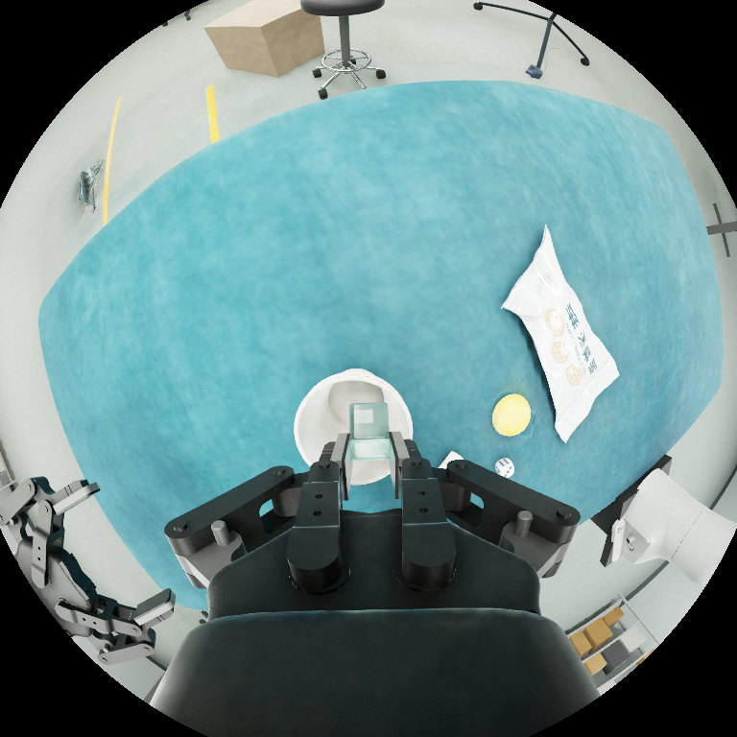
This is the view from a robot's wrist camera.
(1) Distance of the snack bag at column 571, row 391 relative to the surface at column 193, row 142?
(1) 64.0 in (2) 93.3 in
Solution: (1)
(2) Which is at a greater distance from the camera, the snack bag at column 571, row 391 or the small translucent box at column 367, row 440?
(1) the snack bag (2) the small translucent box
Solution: (1)
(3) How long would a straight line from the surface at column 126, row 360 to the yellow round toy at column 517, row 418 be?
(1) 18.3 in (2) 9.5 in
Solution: (1)
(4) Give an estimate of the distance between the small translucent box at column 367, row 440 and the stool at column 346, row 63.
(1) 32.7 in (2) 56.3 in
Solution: (2)
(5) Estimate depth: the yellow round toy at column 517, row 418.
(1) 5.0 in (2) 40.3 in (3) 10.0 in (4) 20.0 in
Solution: (3)
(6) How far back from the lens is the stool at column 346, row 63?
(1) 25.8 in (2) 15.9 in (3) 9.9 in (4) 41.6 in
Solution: (1)
